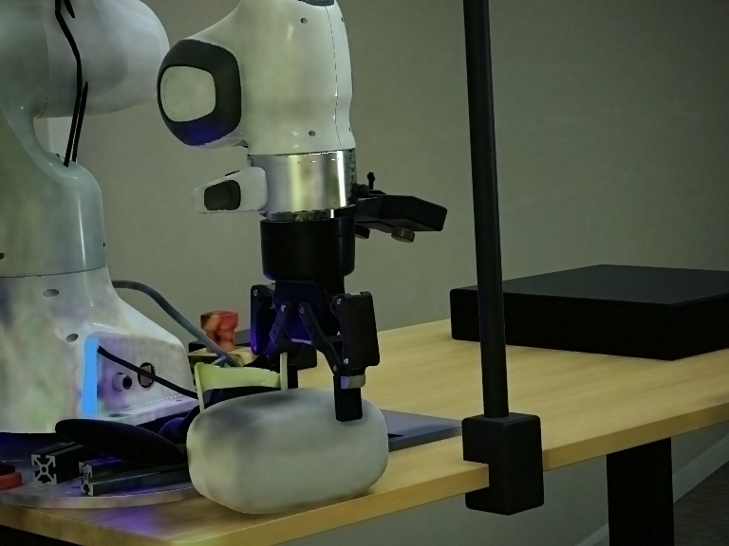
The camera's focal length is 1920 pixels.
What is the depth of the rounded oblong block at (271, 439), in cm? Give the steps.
True size ≈ 15.6 cm
Opposite edges: (197, 395), (360, 492)
Size in pixels = √((360 - 197)² + (492 - 395)²) = 190 px
Depth = focal length · true size / size in pixels = 1920 · 15.6 / 190 = 157.6 cm
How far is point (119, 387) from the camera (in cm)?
173.9
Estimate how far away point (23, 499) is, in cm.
159.6
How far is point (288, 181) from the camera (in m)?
1.51
